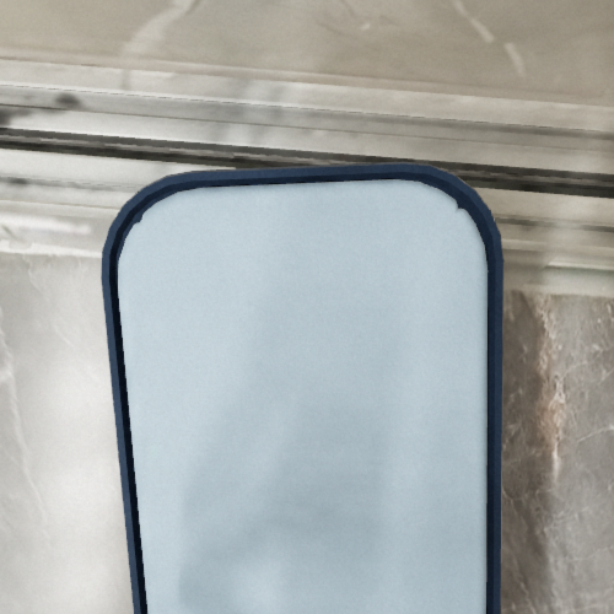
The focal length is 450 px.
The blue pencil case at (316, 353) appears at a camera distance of 106 millimetres.
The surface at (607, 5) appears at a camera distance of 146 millimetres.
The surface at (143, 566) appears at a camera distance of 112 millimetres.
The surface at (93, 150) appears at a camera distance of 235 millimetres.
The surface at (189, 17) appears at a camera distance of 173 millimetres.
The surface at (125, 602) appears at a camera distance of 170 millimetres.
